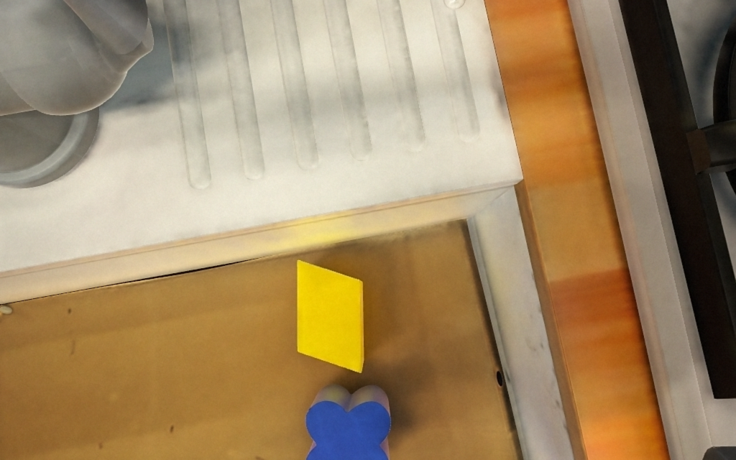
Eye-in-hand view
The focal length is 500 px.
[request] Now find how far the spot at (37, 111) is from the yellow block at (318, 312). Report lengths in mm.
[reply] 122 millimetres.
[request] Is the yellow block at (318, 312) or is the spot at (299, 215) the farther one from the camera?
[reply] The yellow block at (318, 312).
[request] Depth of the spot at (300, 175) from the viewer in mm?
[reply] 167 millimetres.
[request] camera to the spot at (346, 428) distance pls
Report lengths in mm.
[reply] 208 millimetres.
